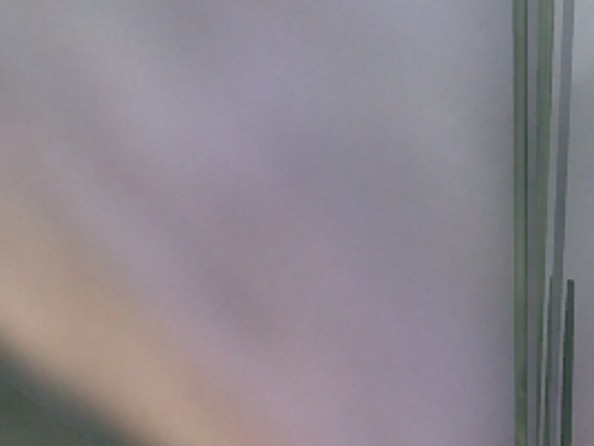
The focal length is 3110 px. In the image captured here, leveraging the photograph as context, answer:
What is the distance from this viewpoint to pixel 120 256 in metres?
2.410

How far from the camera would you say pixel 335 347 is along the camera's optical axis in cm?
225.6

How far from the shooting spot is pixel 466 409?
2179mm

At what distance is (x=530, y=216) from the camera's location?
6.407ft

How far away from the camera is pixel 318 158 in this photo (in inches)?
82.43

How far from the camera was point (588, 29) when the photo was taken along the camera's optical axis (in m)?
1.825

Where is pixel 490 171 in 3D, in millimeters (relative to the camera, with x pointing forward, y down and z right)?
(1951, -32, 121)

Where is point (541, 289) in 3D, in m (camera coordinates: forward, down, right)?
(1.993, 0.043, 0.157)

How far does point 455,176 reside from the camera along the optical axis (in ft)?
6.511

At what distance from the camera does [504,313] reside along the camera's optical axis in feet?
6.744

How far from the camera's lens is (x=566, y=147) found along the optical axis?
187.3 cm
